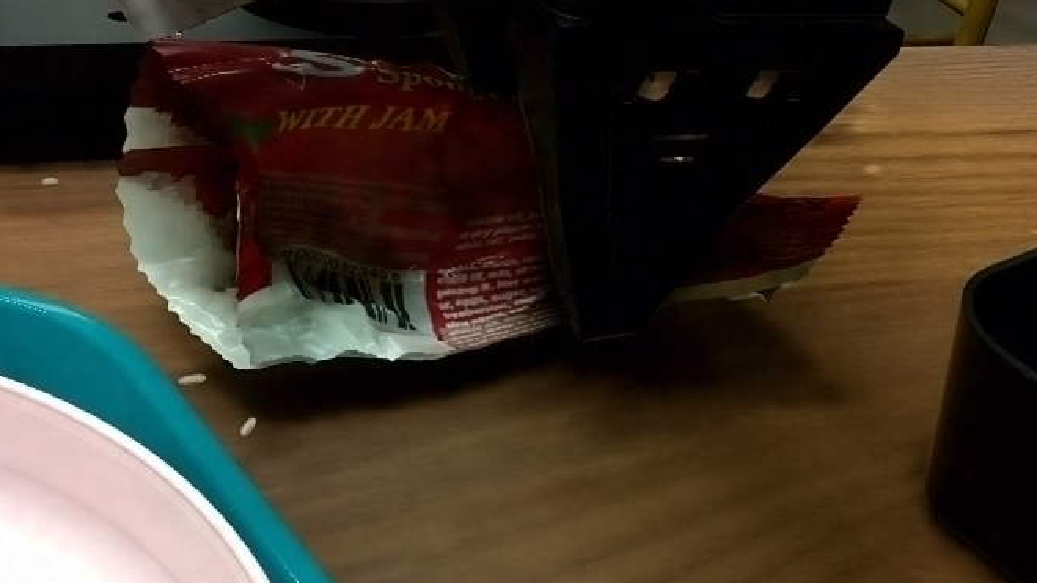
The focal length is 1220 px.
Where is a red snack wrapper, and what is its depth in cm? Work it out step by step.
Location: (239, 190)
Edges: (332, 53), (348, 356)
Span in pixels = sqrt((348 - 332)^2 + (356 - 53)^2) = 303 px
Actual span ≈ 5.9 cm
Distance from the camera = focal length * actual span / span in pixels = 1220 * 5.9 / 303 = 23.8 cm
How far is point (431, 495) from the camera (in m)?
0.228
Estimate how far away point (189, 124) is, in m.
0.235
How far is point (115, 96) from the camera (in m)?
0.294
